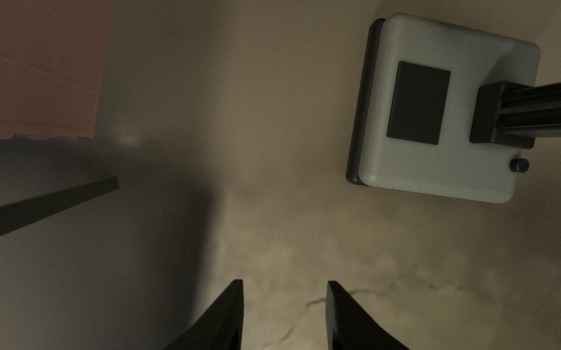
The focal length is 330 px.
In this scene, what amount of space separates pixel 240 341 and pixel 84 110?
948 millimetres

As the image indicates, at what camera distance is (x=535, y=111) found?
746mm

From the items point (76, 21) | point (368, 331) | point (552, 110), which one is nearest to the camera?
point (368, 331)

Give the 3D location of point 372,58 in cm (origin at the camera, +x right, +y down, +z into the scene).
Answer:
(26.4, -33.4, 95.4)

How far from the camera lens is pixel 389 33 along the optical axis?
879 millimetres

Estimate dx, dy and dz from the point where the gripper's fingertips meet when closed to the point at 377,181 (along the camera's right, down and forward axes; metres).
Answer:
(0.261, -0.024, 0.787)

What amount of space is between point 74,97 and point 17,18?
27.1 centimetres

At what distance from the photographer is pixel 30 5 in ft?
1.895

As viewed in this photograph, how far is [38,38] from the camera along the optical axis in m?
0.633

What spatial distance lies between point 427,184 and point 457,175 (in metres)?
0.092

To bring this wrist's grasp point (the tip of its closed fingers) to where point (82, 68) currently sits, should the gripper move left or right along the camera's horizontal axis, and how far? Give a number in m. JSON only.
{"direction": "left", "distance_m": 0.486}

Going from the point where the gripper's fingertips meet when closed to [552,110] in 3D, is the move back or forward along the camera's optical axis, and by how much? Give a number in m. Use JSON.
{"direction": "forward", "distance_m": 0.594}

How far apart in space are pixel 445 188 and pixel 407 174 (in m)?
0.124

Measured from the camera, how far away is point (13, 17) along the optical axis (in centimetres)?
55.6

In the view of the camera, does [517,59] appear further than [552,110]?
Yes

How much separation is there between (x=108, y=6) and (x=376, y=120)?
0.780 meters

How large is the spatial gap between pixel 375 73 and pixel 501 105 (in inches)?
12.62

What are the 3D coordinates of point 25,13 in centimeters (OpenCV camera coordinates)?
(-43.5, -27.6, 57.0)

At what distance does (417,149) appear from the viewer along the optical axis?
902 millimetres

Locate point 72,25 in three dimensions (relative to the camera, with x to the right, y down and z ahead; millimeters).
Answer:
(-458, -330, 735)

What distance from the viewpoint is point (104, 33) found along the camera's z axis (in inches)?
36.19

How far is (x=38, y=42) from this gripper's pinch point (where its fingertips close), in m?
0.757

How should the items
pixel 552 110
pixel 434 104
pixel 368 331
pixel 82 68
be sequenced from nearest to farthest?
pixel 368 331
pixel 552 110
pixel 82 68
pixel 434 104

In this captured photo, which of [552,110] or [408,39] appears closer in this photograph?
[552,110]

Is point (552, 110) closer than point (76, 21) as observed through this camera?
Yes

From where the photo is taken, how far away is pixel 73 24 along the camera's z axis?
2.480ft

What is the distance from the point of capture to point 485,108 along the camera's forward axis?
875 millimetres
